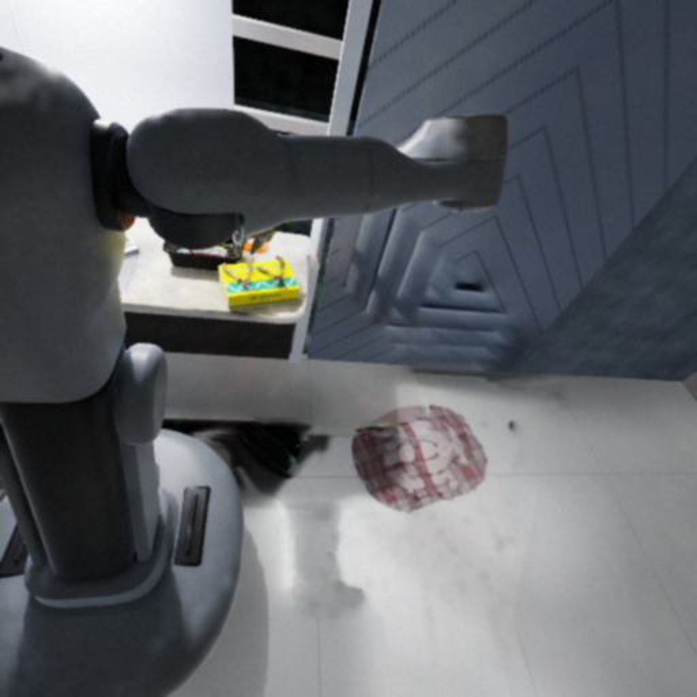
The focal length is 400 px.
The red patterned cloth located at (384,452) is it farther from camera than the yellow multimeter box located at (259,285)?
Yes
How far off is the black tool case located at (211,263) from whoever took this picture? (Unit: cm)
104.2 cm
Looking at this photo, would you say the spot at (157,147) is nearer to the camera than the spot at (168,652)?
Yes
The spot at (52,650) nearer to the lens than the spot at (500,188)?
No
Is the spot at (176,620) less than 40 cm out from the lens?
No
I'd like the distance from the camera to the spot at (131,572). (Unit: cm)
78.3 cm
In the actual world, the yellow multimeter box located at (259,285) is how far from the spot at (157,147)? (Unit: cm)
66.5 cm
